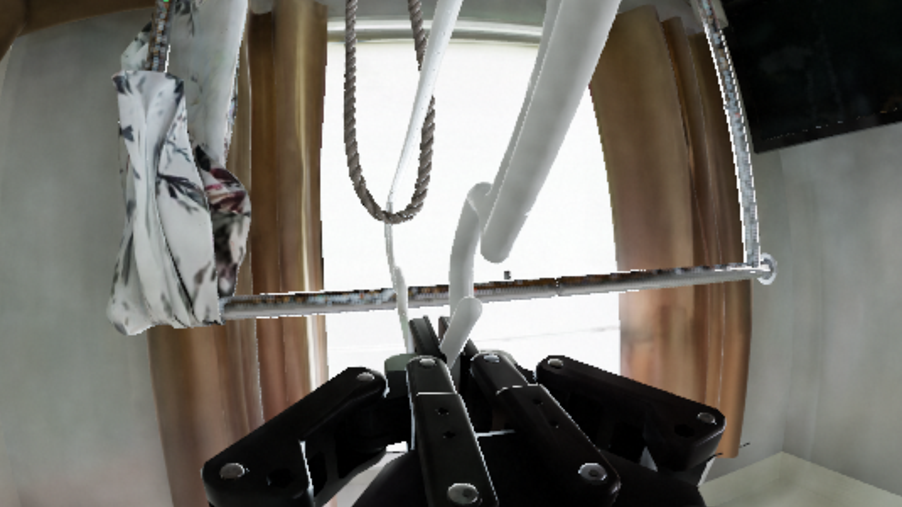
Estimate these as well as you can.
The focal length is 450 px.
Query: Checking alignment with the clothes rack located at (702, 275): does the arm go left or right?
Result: right
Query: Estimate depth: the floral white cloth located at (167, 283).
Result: 36.4 cm
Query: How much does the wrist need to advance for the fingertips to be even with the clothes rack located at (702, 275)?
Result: 21.8 cm
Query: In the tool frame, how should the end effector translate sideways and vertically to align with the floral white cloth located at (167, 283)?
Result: 19.6 cm to the left, then 4.1 cm down
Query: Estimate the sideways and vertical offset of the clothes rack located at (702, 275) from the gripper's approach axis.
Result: 35.9 cm to the right, then 5.3 cm down
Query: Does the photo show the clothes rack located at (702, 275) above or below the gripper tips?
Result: above
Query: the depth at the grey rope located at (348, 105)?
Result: 37.9 cm
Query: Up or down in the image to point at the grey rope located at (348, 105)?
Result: up
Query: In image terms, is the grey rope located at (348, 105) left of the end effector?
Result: yes
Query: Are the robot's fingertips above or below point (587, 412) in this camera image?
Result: above
